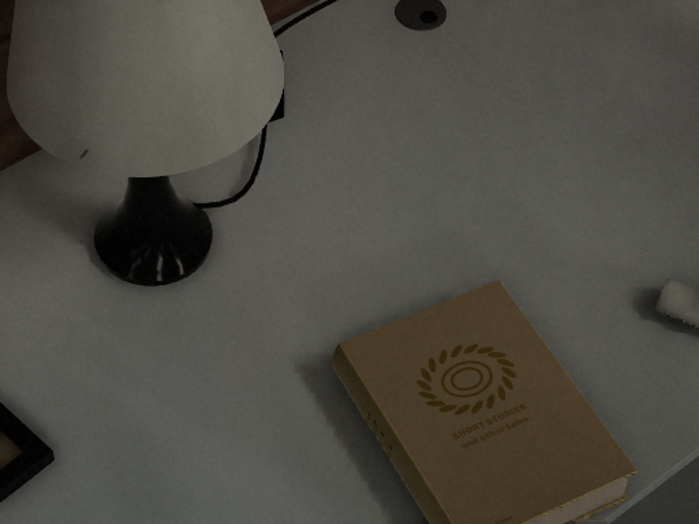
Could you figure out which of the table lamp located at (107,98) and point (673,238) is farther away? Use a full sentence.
Of the pair the table lamp located at (107,98) and point (673,238), the one farther out is point (673,238).
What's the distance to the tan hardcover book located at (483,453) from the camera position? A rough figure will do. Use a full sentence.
The camera is separated from the tan hardcover book located at (483,453) by 1.3 meters.
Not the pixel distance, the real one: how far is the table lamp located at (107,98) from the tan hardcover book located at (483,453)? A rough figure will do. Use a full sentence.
The table lamp located at (107,98) and the tan hardcover book located at (483,453) are 0.4 meters apart.
